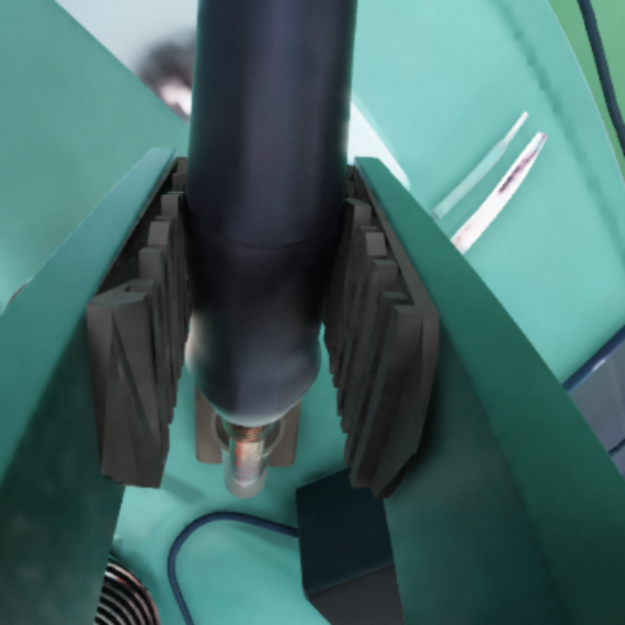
The estimated distance from the dark blue cable at <171, 572> to the tweezers at <483, 219> is 32.7cm.
In the real scene, the dark soldering iron at <254, 115> and the surface at <509, 169> are separated by 24.5cm, point to point.
The straight-line distance between the surface at <222, 399> and the surface at <529, 95> is 24.4cm.
